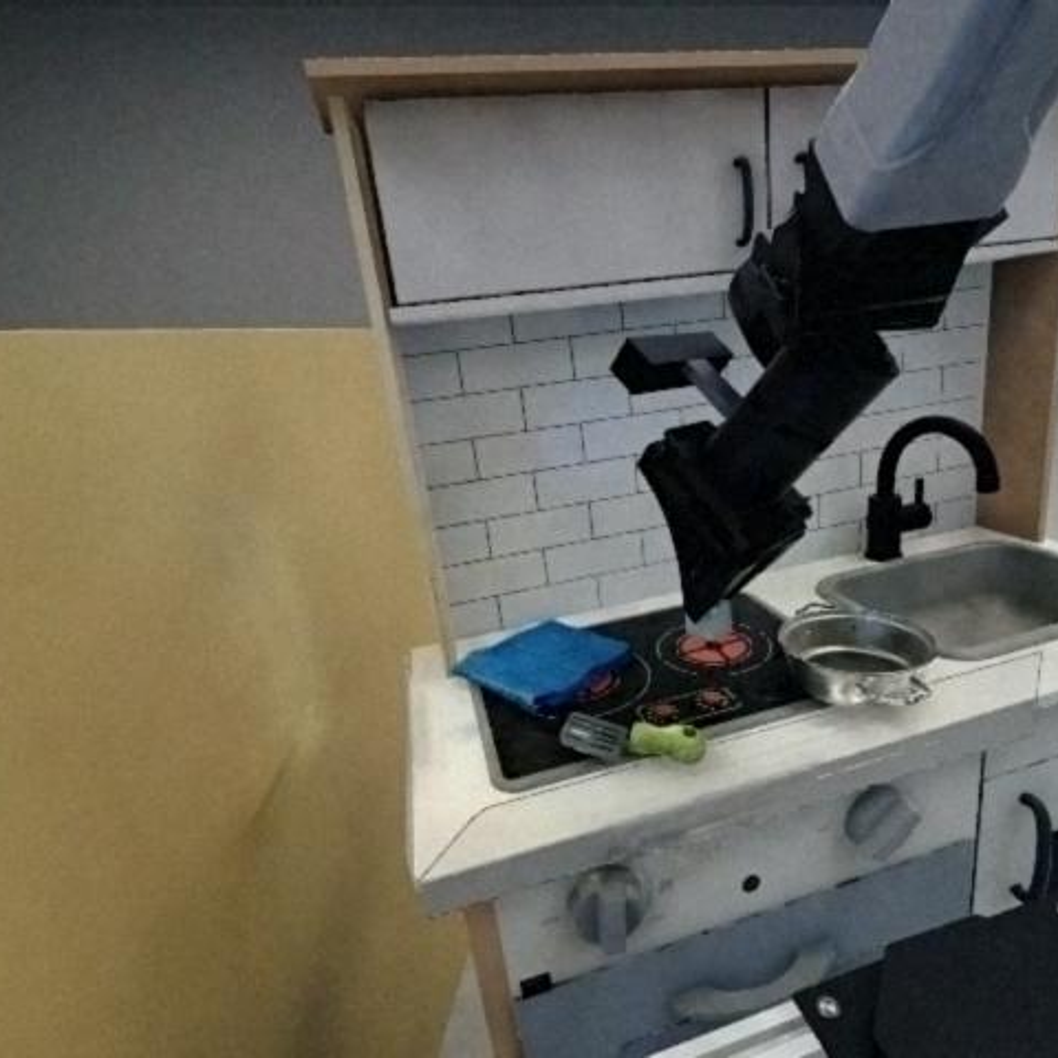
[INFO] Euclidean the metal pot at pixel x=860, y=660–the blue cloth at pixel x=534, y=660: 249 mm
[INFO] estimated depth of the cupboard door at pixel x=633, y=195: 473 mm
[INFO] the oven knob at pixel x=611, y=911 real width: 45 mm
